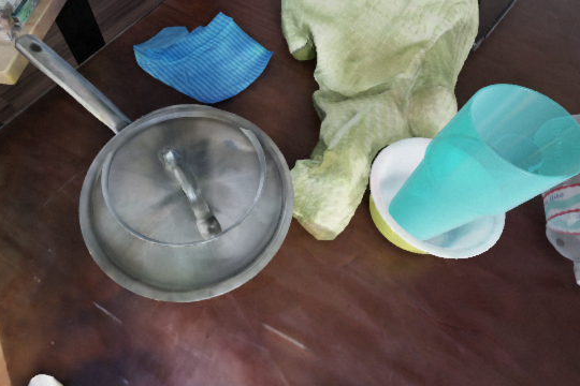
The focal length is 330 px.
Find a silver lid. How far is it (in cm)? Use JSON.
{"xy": [182, 162], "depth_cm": 26.4}
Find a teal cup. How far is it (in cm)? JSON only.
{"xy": [495, 135], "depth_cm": 29.8}
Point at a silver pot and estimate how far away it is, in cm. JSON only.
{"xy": [112, 119], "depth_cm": 33.6}
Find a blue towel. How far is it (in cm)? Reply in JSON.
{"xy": [217, 75], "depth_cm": 47.3}
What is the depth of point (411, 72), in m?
0.428
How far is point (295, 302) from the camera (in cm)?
34.0
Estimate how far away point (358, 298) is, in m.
0.344
